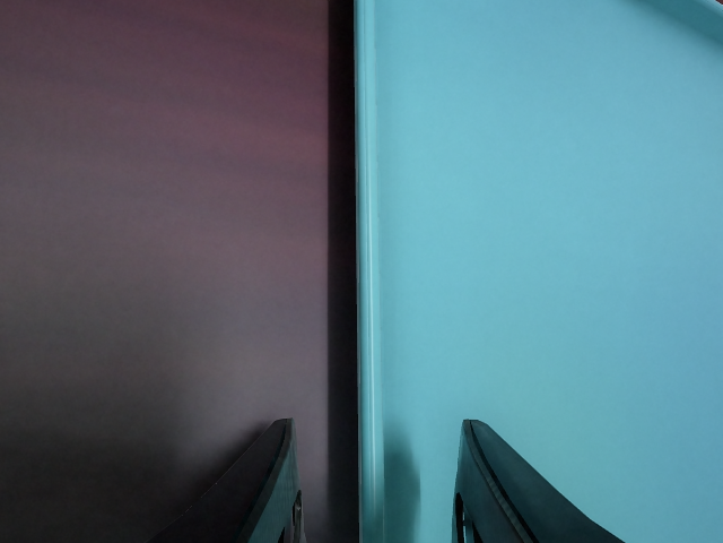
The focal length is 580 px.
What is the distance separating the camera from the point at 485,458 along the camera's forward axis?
8.4cm

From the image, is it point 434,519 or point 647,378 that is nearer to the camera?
point 434,519

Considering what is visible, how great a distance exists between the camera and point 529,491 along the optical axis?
0.240 feet

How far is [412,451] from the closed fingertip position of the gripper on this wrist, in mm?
22

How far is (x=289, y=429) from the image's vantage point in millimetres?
94

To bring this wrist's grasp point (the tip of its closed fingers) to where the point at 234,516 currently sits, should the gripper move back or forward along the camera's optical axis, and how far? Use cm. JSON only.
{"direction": "back", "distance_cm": 3.5}

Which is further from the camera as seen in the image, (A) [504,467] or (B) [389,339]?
(B) [389,339]

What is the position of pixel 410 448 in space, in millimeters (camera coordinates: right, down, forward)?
(10, 37, 121)

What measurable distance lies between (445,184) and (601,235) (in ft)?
0.191

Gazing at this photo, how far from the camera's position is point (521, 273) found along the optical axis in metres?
0.149

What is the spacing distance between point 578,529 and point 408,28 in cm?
12.3

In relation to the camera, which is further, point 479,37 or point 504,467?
point 479,37

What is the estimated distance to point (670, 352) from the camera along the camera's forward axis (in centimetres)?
17.5

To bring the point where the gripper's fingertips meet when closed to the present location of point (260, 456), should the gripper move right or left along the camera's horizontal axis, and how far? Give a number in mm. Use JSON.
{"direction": "left", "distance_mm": 17}

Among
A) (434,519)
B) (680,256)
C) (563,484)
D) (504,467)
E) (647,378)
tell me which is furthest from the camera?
(680,256)

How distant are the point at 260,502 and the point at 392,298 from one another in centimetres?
6.4

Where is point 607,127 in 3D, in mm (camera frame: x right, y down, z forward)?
(78, -46, 182)

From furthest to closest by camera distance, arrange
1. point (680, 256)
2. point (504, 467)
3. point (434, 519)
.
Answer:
1. point (680, 256)
2. point (434, 519)
3. point (504, 467)

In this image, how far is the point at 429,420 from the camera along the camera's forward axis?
0.125m

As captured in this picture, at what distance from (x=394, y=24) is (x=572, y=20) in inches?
2.93

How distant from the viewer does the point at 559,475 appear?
0.141 meters

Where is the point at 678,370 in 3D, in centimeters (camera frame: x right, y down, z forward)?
(9.6, 3.0, 17.5)

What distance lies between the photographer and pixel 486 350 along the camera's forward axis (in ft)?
0.450

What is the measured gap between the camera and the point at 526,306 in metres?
0.147

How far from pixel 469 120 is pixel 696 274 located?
0.101 meters

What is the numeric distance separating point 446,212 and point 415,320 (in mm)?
29

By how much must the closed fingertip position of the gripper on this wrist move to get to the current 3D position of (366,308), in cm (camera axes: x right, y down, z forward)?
(-0.1, -2.5, 0.6)
